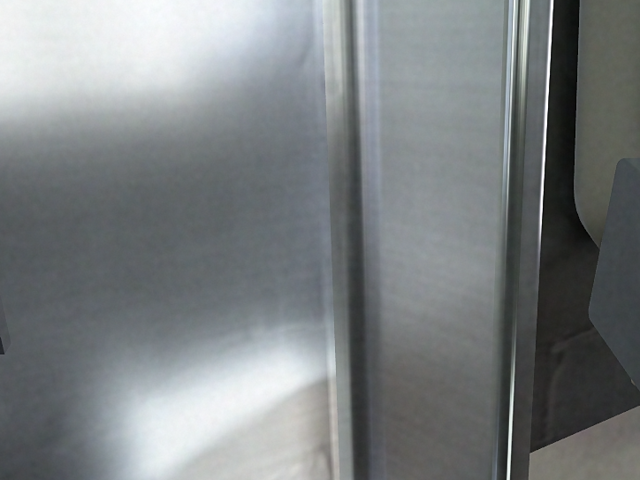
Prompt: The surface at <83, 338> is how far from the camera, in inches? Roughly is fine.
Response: 8 inches

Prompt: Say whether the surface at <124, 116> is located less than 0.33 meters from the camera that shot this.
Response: Yep

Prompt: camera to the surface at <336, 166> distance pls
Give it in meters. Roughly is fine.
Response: 0.25 meters

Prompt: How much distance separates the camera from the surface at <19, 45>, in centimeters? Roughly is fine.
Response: 19 centimeters

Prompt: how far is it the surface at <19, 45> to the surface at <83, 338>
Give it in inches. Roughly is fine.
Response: 3 inches

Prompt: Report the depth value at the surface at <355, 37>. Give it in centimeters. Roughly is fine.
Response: 24 centimeters

